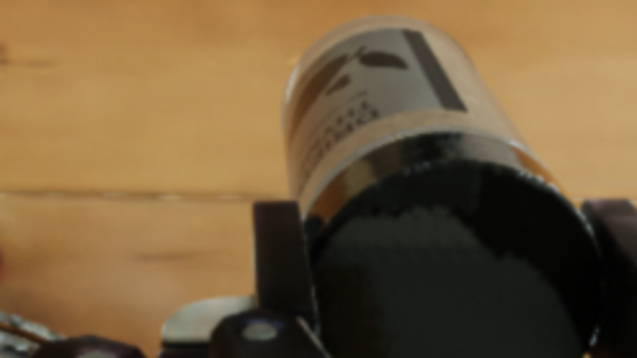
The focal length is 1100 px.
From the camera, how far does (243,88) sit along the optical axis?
305 mm

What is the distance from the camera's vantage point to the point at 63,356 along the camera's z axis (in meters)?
0.12

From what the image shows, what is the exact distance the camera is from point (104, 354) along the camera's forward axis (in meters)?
0.12

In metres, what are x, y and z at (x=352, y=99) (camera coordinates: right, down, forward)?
(0.006, -0.014, 0.187)

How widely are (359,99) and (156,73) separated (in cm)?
12.8

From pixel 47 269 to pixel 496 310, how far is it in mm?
193

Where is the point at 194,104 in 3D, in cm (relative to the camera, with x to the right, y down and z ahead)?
(-3.5, -2.1, 30.5)

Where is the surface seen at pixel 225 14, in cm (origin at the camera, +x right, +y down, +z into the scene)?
(-2.5, -4.5, 29.7)

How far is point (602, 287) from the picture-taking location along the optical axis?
15.9 centimetres

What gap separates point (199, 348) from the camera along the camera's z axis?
0.13 meters

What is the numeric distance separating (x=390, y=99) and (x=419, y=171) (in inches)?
1.24

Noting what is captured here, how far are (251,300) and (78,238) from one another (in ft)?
0.62

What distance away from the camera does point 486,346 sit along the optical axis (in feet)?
0.53

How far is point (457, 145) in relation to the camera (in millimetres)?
157

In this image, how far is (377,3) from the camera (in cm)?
29.9

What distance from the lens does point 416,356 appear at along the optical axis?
0.530ft

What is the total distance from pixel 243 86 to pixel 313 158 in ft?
0.42
